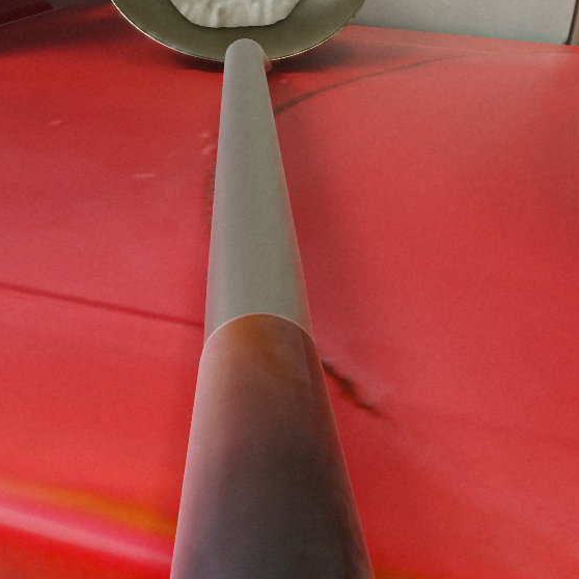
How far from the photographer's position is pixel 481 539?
13.4 cm

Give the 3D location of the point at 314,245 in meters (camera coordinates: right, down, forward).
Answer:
(0.008, -0.012, 0.238)

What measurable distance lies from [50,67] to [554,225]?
277 mm

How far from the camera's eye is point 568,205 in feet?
0.884

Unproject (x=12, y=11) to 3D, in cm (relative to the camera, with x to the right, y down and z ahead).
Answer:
(-18.3, -18.1, 55.9)

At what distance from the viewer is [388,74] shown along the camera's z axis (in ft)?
1.393

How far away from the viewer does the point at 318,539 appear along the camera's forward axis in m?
0.094

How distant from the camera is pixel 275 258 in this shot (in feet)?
0.551

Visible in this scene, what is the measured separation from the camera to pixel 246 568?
0.088 metres

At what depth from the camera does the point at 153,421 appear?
0.164 m

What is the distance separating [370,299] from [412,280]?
0.055ft

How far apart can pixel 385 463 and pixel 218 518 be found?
0.062 meters

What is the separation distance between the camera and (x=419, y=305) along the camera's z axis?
20.6cm

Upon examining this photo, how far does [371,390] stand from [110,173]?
154 mm

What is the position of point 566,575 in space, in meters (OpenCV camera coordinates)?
(0.048, 0.049, 0.127)

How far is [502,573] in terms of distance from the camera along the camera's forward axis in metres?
0.127
